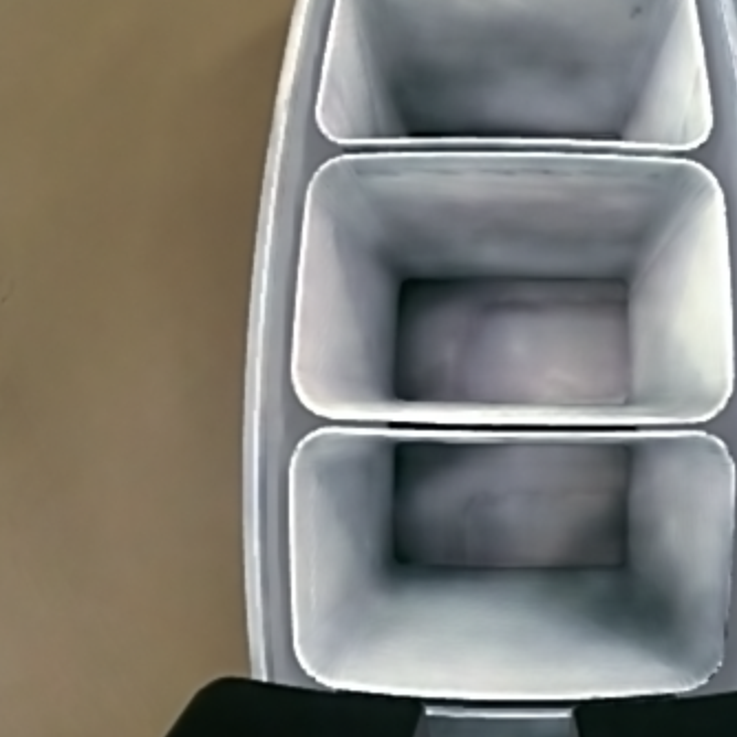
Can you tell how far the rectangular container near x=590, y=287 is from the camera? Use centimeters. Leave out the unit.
19.8
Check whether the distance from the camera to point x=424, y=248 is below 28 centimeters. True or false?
True
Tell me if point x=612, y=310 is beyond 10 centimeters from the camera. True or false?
True
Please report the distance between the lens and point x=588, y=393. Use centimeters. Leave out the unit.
19.6
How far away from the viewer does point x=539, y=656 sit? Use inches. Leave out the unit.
4.9
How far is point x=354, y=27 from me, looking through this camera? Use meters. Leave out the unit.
0.143
